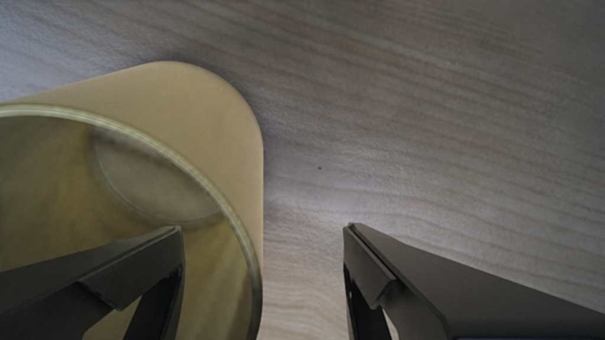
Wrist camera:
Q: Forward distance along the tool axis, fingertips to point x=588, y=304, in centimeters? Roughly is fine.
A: Around 7 cm.
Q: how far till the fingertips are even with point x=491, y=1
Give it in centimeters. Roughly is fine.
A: Around 7 cm.
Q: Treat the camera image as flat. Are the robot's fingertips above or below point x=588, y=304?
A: Above.
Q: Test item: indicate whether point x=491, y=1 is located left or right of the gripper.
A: Right.
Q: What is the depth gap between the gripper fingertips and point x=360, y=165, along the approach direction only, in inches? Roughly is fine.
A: Around 3 in.
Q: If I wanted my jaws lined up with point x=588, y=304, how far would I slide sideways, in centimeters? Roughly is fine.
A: 14 cm right.
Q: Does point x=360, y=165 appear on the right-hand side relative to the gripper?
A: Yep.
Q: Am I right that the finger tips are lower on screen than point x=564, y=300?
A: Nope.
